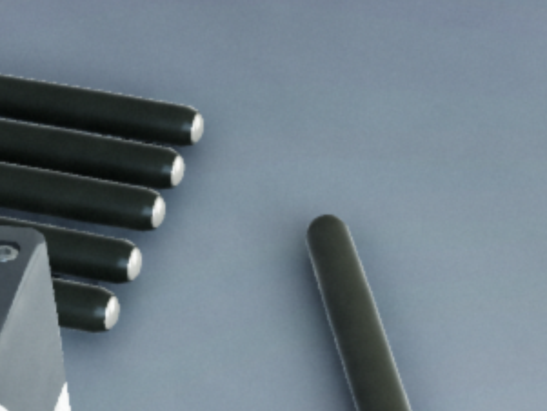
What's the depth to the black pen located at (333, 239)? ~42.2 centimetres
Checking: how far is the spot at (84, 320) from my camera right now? ~41.1 centimetres
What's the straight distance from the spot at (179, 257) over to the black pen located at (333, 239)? ~3.7 centimetres
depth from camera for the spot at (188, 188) ~45.2 centimetres
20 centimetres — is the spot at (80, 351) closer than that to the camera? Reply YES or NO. NO
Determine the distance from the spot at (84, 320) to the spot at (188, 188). ~5.5 centimetres
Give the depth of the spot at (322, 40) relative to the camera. ~49.4 centimetres
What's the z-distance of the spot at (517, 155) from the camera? ~45.9 centimetres
